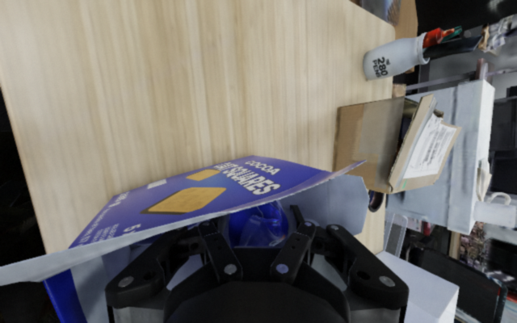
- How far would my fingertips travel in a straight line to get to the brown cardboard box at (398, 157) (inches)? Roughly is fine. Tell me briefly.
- Roughly 9 inches.
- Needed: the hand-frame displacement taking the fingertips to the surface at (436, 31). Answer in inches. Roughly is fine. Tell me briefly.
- Approximately 12 inches right, 10 inches up and 6 inches forward.
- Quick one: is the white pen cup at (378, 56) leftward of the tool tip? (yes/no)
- No.
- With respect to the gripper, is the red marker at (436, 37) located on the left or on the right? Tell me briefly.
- Pretty sure it's right.
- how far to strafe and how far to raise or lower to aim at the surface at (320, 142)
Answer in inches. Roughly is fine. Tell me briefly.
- Move 5 inches right and 3 inches up.
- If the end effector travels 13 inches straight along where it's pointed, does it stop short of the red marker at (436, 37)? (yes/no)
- No.
